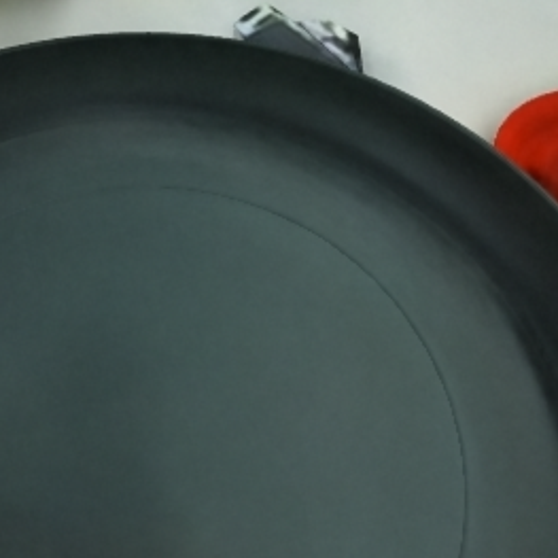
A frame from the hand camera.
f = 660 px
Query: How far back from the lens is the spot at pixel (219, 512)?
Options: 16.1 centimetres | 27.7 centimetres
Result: 16.1 centimetres
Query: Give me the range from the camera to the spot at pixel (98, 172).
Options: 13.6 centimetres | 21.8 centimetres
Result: 21.8 centimetres
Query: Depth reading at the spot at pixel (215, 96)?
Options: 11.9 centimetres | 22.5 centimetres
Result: 22.5 centimetres
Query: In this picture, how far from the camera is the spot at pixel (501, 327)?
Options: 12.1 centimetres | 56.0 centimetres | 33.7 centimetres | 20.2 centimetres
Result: 20.2 centimetres
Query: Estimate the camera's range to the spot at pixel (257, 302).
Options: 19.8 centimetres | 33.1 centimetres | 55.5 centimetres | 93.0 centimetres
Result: 19.8 centimetres
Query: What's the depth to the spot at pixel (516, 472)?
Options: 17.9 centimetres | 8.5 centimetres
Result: 17.9 centimetres
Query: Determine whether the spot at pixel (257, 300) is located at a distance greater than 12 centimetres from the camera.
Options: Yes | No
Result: Yes
